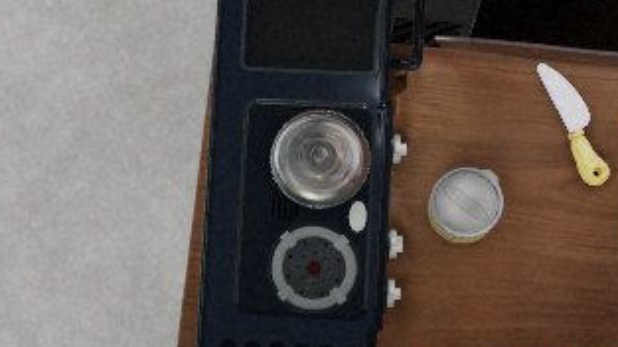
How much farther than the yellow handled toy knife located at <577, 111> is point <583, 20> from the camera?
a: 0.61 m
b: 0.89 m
a
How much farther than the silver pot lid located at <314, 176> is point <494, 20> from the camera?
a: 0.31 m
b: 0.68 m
b
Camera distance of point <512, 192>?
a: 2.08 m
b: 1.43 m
b
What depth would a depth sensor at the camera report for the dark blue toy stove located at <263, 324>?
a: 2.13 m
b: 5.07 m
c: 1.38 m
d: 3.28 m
c
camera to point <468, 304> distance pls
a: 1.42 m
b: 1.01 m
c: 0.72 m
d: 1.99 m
a
